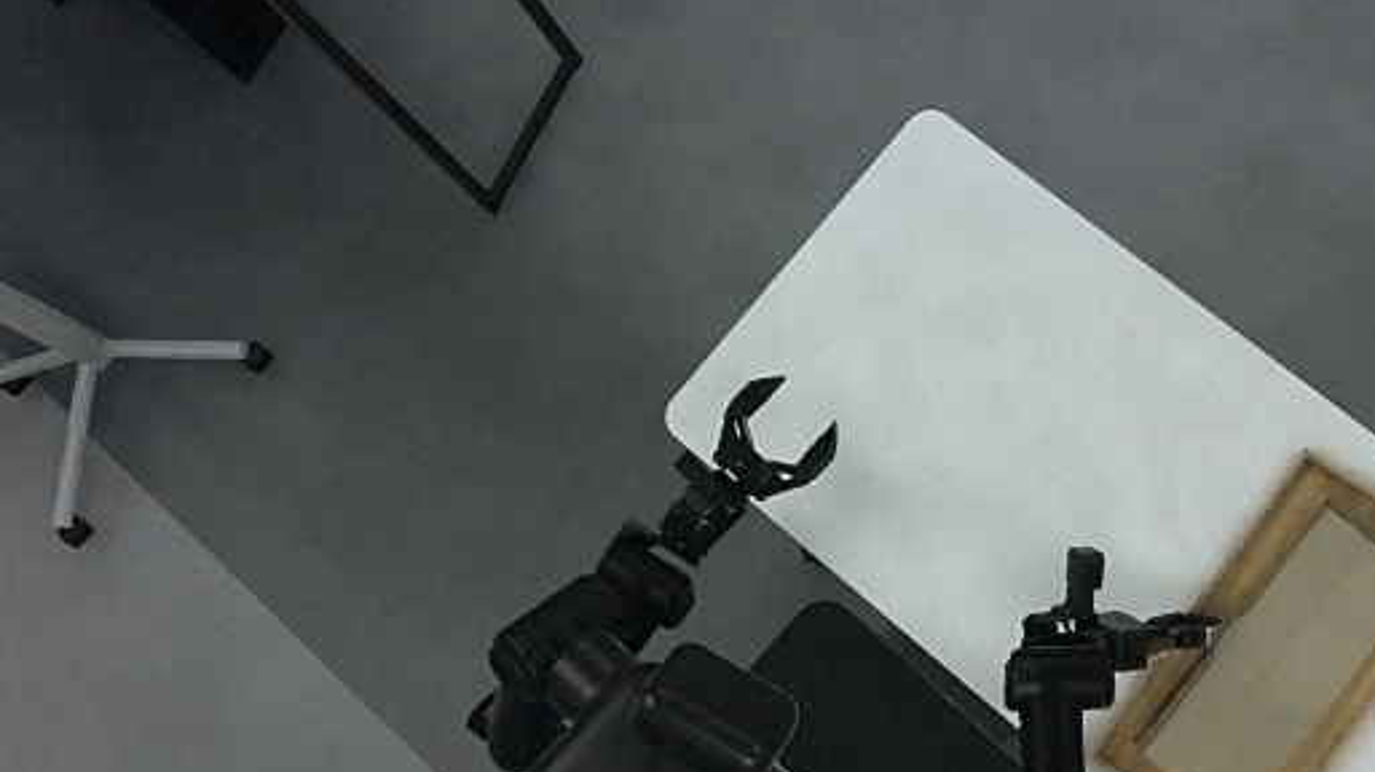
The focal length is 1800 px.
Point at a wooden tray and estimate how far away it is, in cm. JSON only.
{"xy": [1370, 671], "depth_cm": 231.8}
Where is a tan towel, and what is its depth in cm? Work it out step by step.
Position in the image: (1261, 647)
Endpoints: (1227, 616), (1334, 699)
Span in the image = √((1334 − 1227)² + (699 − 616)²) = 135 px
Physical span ≈ 17.5 cm
Distance = focal length × physical span ÷ span in the image = 1800 × 17.5 ÷ 135 = 233.3 cm
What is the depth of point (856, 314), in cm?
254.1
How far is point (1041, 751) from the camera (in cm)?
210.0
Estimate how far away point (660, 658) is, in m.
3.34
